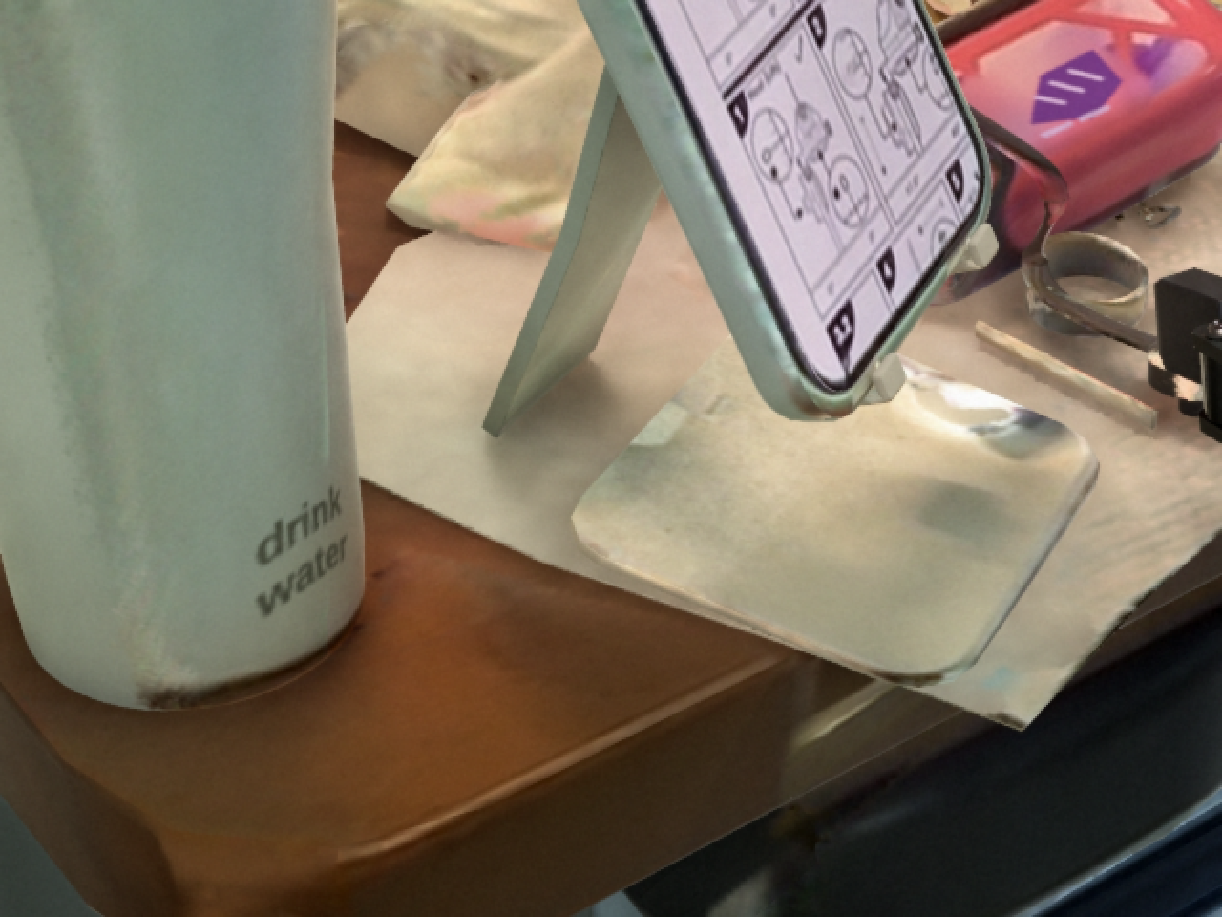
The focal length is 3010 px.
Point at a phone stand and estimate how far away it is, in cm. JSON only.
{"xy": [745, 499], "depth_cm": 54.8}
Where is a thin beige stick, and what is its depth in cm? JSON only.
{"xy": [993, 339], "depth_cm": 58.5}
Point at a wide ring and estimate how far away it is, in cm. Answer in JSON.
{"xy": [1083, 247], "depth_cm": 60.2}
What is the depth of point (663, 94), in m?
0.467
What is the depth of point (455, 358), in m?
0.589
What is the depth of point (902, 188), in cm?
51.8
